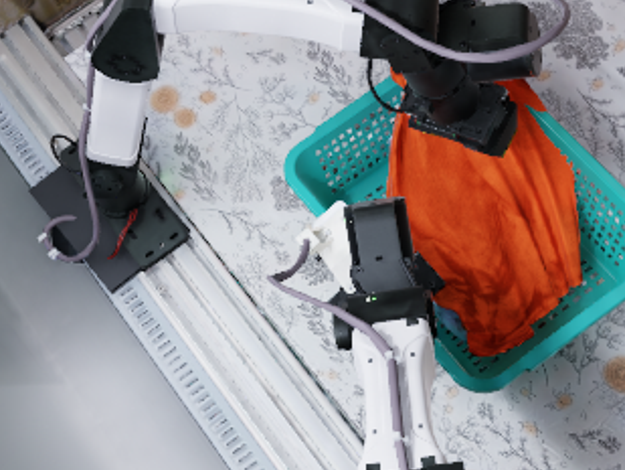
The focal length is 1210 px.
Query: The spot at [290, 51] and the spot at [534, 379]: which of them is farther from the lens?
Result: the spot at [290, 51]
Query: Based on this photo, what's the distance between the spot at [168, 138] and the teal plastic basket at pixel [577, 321]?
Result: 1.8 feet
Query: Which sits further from the lens, the spot at [227, 173] or the spot at [577, 426]?
Result: the spot at [227, 173]
Query: what is distance of the teal plastic basket at pixel [577, 321] to the camera
Result: 3.9 feet
Query: Is the spot at [611, 400] nearer than 8 feet to the camera or not? True or false?
Result: true
Query: Looking at this photo, what's the depth of the spot at [320, 37]?
Result: 3.4 feet
